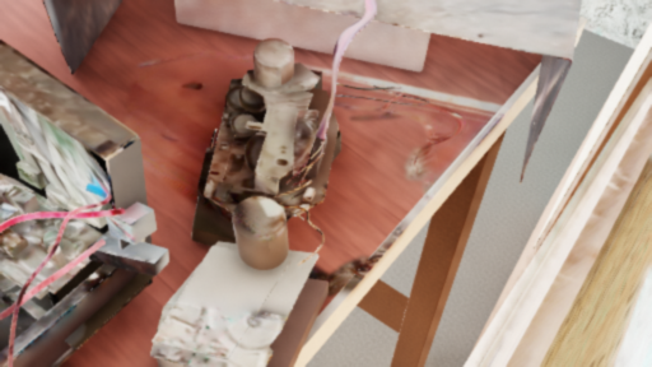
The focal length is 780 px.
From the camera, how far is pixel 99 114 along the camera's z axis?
1.454 ft

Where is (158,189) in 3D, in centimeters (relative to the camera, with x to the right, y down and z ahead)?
(-13.2, 0.5, 61.5)

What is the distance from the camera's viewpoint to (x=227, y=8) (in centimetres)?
72.0

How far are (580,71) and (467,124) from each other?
4.490 ft

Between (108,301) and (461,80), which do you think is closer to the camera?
(108,301)

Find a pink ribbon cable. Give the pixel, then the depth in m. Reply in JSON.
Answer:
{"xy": [322, 129], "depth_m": 0.530}

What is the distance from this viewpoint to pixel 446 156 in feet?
2.164

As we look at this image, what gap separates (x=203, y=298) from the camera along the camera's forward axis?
0.497m

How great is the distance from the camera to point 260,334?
1.592 ft

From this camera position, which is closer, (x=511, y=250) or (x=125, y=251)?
(x=125, y=251)

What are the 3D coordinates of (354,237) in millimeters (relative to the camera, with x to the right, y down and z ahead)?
(22, 41, 597)

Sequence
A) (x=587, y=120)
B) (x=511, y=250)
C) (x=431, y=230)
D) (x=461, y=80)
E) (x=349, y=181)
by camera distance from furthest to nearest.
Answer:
(x=587, y=120), (x=511, y=250), (x=431, y=230), (x=461, y=80), (x=349, y=181)

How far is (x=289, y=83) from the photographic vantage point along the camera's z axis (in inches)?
23.39

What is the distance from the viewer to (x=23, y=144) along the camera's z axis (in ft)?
1.639

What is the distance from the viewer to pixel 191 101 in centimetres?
68.2

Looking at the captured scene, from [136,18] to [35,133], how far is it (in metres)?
0.300

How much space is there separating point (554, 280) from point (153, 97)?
1.403ft

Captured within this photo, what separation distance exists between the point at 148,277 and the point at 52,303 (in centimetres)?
6.1
